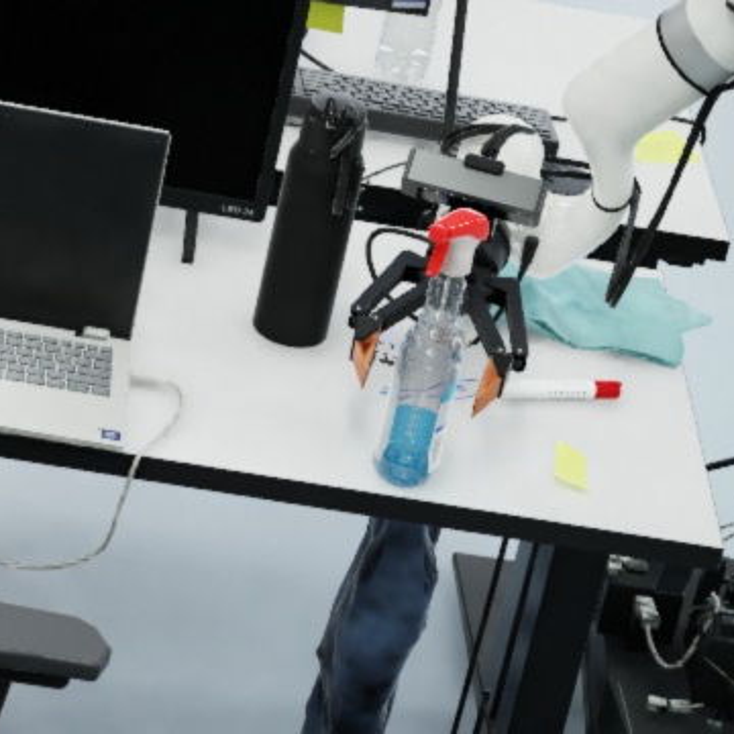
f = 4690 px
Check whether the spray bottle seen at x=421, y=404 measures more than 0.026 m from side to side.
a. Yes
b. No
a.
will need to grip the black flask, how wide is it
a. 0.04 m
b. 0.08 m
b.
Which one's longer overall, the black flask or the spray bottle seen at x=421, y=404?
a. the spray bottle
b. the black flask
b.
